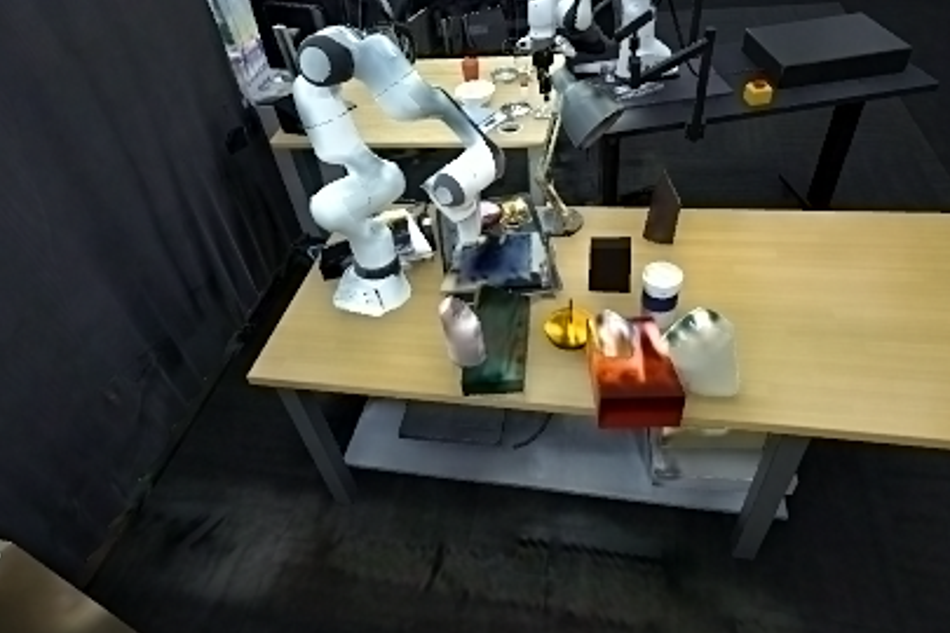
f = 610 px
distance from camera to the white bag at 697,343 (cm)? Tell me briefly.
=> The depth is 127 cm.
Please, the length of the red box at 634,371 (cm)? Tell me briefly.
=> 25 cm.
Not the length, the width: how wide is the red box at 634,371 (cm)? Tell me briefly.
=> It measures about 18 cm.
Please report the distance between the lens and the dark grey box at 817,43. Give it in cm. Tell me briefly.
=> About 223 cm.
Set the gripper width for the white bag at 697,343: how wide is it (cm)? Tell me briefly.
=> About 15 cm.
Please tell me the depth of the red box at 634,371 as seen from the camera. Give it in cm. Tell me briefly.
=> I'd estimate 131 cm.
